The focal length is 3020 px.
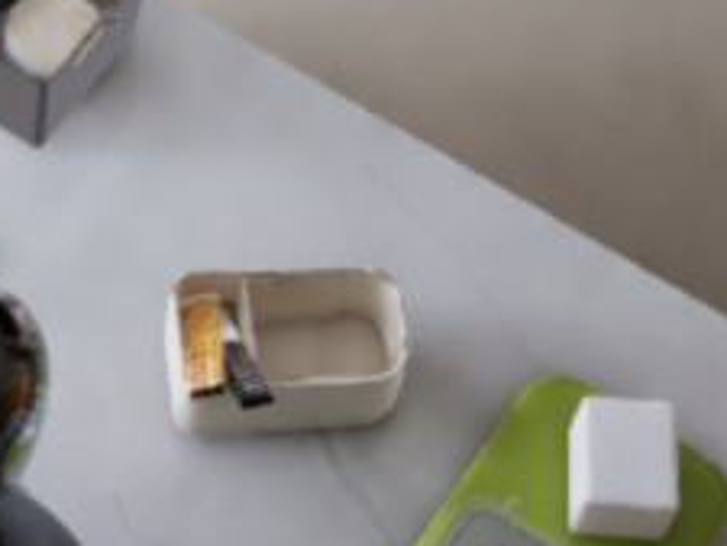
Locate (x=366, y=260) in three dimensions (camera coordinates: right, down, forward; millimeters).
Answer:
(3, -13, 2955)

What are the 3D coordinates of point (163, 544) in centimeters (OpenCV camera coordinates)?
(-18.5, 25.1, 278.8)

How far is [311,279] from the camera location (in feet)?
9.308

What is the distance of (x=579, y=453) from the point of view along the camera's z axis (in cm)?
278.4

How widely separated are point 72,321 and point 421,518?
384 mm

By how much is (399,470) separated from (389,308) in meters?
0.154

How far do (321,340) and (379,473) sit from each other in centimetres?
14.5

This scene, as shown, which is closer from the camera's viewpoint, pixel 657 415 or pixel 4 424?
pixel 4 424

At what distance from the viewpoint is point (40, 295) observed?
113.90 inches

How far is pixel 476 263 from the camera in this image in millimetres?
2968

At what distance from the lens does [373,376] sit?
9.483 feet

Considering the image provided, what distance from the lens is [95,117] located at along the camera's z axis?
2993 mm

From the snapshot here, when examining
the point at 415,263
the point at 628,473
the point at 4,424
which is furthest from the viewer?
the point at 415,263

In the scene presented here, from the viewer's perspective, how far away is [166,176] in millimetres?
2972

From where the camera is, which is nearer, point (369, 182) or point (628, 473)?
point (628, 473)

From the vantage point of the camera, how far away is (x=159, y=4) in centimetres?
306.4
